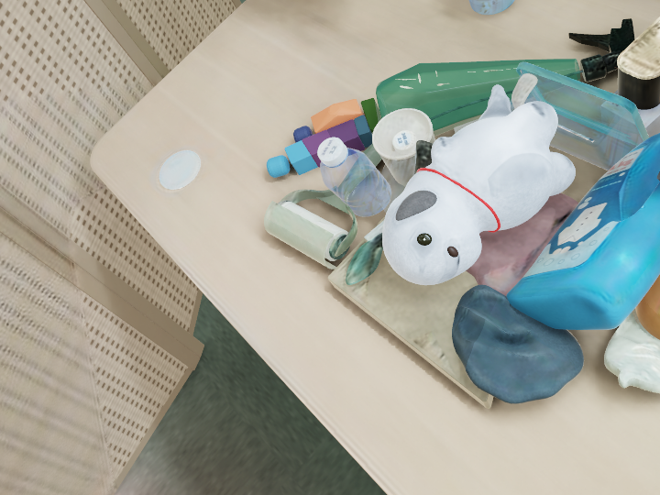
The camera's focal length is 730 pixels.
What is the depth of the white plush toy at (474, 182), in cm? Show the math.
Actual size: about 22.8 cm
Edges: (385, 256), (557, 114)
Size in pixels = sqrt((557 - 385)^2 + (256 - 114)^2) = 223 px
Depth = focal length * actual size / size in pixels = 730 * 22.8 / 223 = 74.6 cm
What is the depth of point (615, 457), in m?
0.69
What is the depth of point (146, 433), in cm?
169.0
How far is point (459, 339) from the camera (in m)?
0.77
